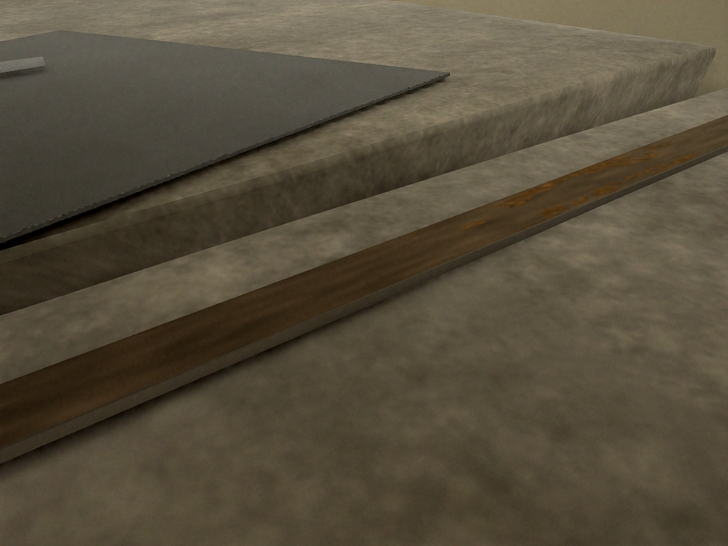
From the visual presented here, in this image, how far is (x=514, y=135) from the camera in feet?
1.023

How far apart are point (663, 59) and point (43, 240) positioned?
34.3cm

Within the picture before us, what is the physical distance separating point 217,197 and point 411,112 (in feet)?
0.348

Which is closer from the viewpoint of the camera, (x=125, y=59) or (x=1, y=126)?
(x=1, y=126)

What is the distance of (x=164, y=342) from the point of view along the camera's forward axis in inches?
5.68

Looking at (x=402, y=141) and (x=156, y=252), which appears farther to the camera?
(x=402, y=141)

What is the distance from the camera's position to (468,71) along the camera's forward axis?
1.133 ft

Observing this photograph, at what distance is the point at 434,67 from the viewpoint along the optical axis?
0.356m

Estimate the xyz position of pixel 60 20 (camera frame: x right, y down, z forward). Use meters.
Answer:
(-0.282, -0.235, 0.580)

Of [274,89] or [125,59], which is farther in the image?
[125,59]

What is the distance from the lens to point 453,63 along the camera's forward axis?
36.4 centimetres

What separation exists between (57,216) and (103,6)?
0.580 m

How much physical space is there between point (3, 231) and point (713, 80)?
41.6cm

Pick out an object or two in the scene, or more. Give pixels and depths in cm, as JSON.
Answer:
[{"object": "long flat brown strip", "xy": [390, 265], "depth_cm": 17.2}, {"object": "dark grey sheet", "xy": [73, 146], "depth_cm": 23.8}]

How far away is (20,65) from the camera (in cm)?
35.2

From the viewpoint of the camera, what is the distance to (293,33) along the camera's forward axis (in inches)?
18.75

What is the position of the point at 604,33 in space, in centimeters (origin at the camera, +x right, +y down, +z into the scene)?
(16.6, -16.5, 43.2)

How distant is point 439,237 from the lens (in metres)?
0.186
